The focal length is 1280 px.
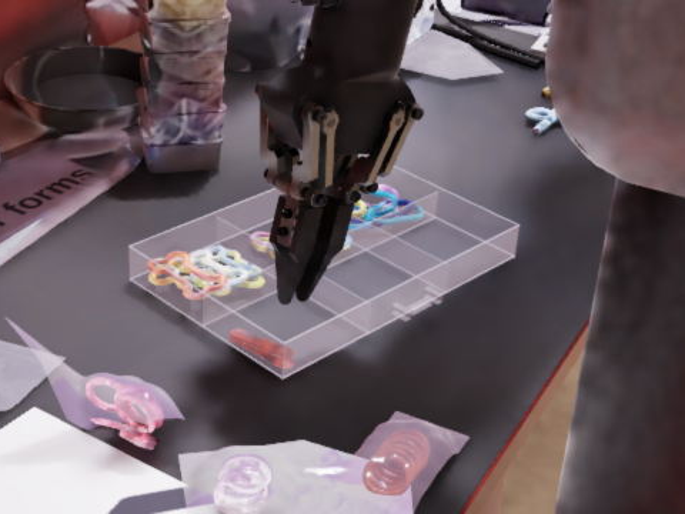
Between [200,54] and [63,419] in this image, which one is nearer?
[63,419]

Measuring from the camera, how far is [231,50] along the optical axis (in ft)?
3.463

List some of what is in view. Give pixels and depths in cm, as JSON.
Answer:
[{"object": "flat grey sheet", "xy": [453, 59], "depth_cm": 109.8}]

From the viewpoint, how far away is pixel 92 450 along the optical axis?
0.628m

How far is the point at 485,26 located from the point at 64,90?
1.375 feet

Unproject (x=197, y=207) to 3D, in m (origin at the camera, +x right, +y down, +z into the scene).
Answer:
(-0.097, -0.033, 0.855)

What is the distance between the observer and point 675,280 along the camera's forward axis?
0.431m

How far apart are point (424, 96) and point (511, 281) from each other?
0.288 meters

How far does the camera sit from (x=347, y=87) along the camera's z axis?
63.4 centimetres

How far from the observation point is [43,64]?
98.4cm

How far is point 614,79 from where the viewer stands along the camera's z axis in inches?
14.17

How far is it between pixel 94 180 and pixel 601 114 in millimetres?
564

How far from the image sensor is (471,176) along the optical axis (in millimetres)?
920

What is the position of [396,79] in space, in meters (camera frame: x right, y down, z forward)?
(0.028, -0.091, 0.660)

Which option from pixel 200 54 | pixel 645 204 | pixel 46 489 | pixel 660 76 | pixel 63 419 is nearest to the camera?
pixel 660 76

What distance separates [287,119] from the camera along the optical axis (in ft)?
2.037

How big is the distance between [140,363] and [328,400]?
10.6 cm

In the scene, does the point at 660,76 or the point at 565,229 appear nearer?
the point at 660,76
